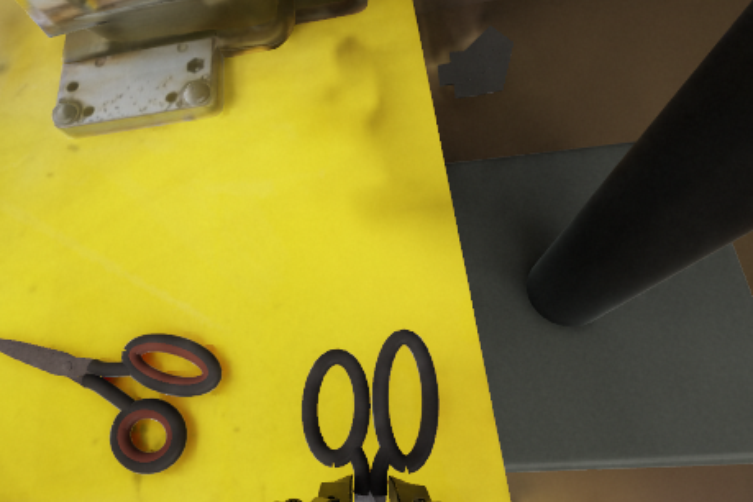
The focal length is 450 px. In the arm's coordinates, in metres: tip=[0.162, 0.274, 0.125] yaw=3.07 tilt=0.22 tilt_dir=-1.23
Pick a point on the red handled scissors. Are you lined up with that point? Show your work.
Red handled scissors: pixel (153, 379)
Going straight down, the gripper lands at: (375, 471)
Error right in the image ≈ -0.145 m
Error up in the image ≈ 0.052 m
Image right, in the arm's axes = (cos(yaw), sin(yaw)) = (cos(3.07), sin(3.07)) = (-0.997, 0.072)
Image up, in the arm's axes = (-sin(yaw), cos(yaw)) = (-0.072, -0.997)
Move = error right × image right + error up × image up = -0.145 × (-0.997, 0.072) + 0.052 × (-0.072, -0.997) = (0.141, -0.062) m
New position = tip + move = (0.162, 0.274) + (0.141, -0.062) = (0.303, 0.212) m
Distance to move = √(0.141² + (-0.062)²) = 0.154 m
Lined up (within 0.02 m)? 0.154 ≥ 0.02, so no
